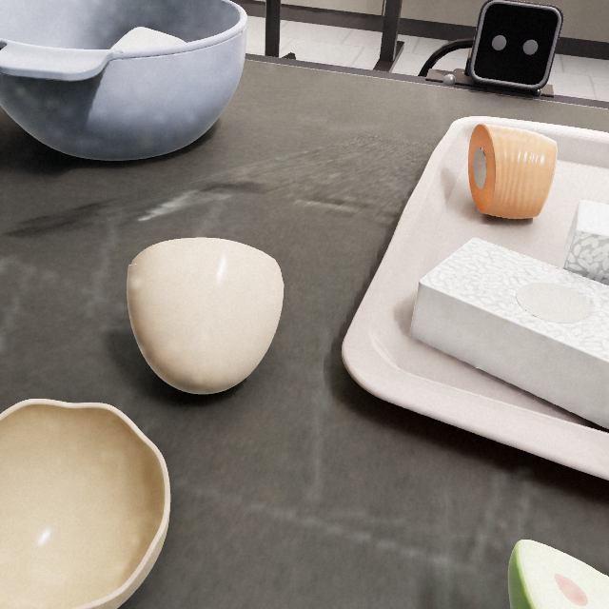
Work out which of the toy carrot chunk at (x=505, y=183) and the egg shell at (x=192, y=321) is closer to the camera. Going with the egg shell.
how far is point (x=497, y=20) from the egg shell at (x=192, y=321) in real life They're about 12.4 inches apart.
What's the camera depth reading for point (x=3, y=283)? Around 8.8 inches.
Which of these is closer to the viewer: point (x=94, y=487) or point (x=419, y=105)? Point (x=94, y=487), by the look of it.
